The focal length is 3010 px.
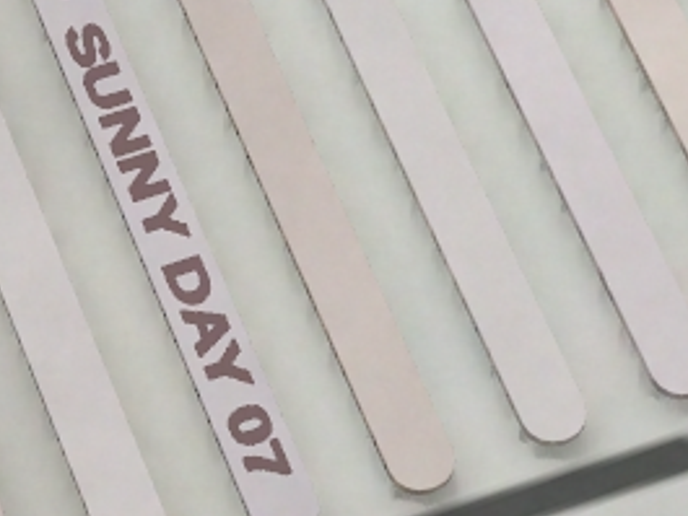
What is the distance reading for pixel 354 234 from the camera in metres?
0.44

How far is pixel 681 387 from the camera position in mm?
430

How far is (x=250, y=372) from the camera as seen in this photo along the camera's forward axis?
427 mm

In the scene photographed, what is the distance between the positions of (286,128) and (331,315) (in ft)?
0.10

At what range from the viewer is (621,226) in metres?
0.44

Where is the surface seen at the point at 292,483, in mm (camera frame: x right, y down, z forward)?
(-7, 31, 420)

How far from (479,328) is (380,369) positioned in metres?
0.02

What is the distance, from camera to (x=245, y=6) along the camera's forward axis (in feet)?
1.49

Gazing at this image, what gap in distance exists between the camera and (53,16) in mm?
450

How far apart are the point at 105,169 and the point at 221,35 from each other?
29 mm

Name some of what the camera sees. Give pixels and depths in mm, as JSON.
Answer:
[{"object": "loose stick", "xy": [497, 299], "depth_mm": 435}]

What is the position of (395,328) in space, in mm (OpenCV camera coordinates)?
(7, 10, 431)

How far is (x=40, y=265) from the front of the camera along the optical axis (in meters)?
0.43

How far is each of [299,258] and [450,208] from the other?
24mm

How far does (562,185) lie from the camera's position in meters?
0.44
